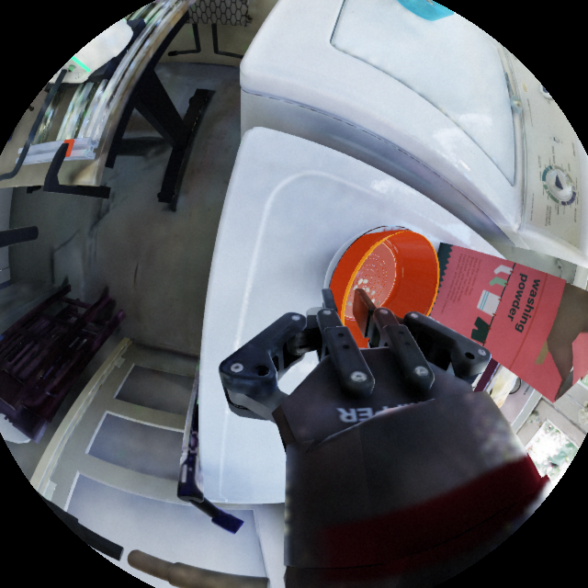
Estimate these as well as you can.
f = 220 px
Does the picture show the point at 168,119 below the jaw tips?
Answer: No.
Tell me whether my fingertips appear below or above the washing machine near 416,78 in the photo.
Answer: In the photo, the fingertips are below the washing machine near 416,78.
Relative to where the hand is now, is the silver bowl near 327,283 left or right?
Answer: Left!
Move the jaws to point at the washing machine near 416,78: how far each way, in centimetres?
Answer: Move the gripper 12.8 cm to the right and 27.6 cm up.
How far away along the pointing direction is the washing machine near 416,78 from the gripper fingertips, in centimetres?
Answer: Approx. 12.0 cm.
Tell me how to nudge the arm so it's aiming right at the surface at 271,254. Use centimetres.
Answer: Just 6.0 cm to the left and 2.3 cm up.
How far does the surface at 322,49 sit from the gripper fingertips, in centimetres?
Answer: About 28.9 cm.
